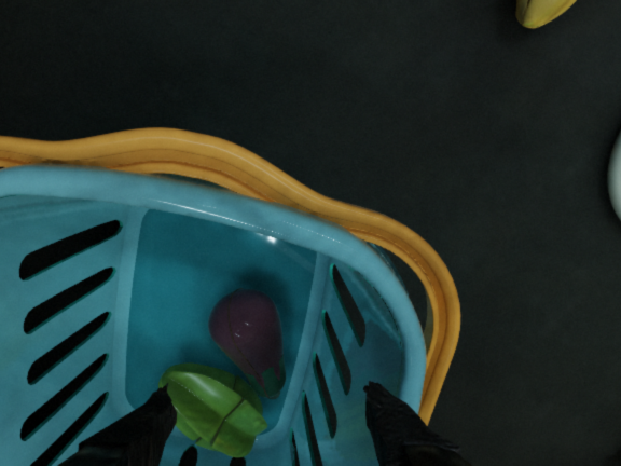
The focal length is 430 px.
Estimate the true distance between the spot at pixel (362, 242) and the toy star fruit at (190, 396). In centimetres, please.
roughly 18.0 centimetres
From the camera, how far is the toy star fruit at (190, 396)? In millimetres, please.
roughly 258 millimetres
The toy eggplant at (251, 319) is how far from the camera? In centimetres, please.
roughly 23.7 centimetres
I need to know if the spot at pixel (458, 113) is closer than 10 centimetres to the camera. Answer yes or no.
no
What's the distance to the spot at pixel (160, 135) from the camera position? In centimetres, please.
roughly 12.7 centimetres
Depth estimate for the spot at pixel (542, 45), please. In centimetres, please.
roughly 23.5 centimetres
